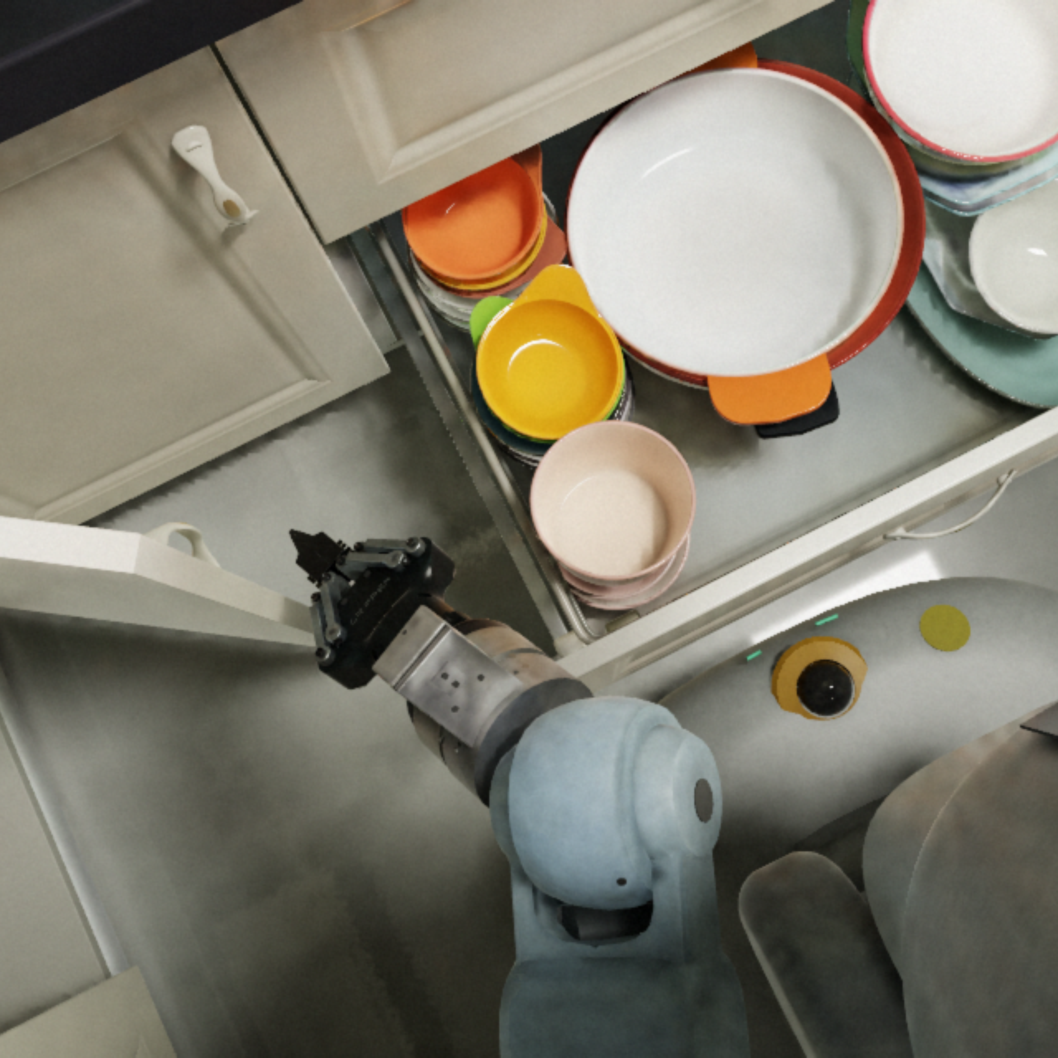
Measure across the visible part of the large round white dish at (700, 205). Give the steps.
Real span ≈ 25.0 cm
Edges: (605, 124), (864, 321)
Apparent span = sqrt((864 - 605)^2 + (321 - 124)^2) = 325 px
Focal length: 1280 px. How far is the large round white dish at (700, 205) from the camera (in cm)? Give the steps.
Depth = focal length * real span / apparent span = 1280 * 25.0 / 325 = 98.5 cm
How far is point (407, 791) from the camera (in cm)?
122.1
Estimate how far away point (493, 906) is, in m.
1.20
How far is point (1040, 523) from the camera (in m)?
1.25
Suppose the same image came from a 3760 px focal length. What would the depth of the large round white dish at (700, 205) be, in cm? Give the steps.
Depth = focal length * real span / apparent span = 3760 * 25.0 / 325 = 289.2 cm
